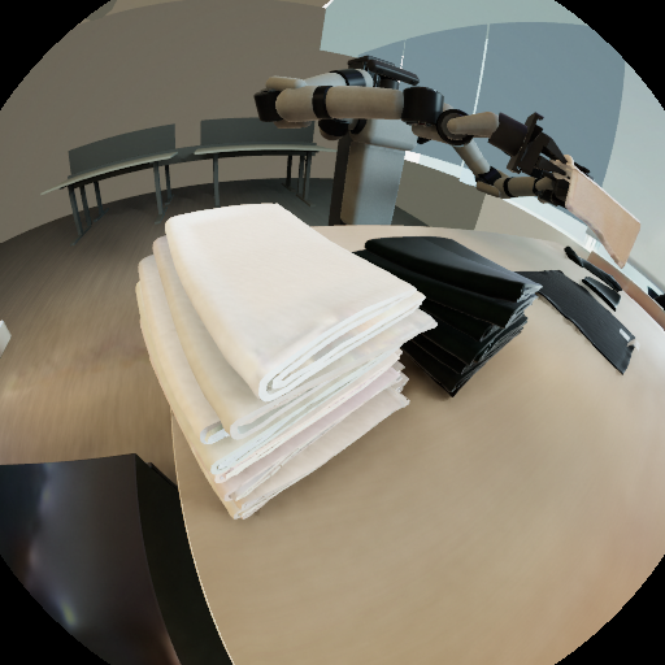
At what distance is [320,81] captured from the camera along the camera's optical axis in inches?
16.38

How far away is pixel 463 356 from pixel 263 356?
6.35 inches

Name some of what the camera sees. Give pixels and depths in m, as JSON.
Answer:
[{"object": "black towel", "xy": [591, 320], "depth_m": 0.405}]

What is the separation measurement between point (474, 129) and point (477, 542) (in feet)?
1.496

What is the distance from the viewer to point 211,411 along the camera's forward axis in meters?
0.096

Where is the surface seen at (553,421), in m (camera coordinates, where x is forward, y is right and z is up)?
(0.217, 0.237, -0.095)

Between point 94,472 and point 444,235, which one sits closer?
point 94,472

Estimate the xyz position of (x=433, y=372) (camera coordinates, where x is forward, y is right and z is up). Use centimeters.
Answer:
(22.3, 8.6, -3.4)

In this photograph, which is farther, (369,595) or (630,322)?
(630,322)

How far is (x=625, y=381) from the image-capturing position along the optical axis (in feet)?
0.907

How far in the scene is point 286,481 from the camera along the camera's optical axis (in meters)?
0.129

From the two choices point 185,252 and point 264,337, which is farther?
point 185,252

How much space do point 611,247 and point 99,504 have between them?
2.458ft

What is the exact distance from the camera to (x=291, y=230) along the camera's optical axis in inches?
7.73

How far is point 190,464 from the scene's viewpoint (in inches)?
6.35

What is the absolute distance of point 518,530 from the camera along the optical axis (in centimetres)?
13.7

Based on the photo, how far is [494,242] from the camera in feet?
2.144

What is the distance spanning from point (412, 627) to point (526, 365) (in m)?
0.302
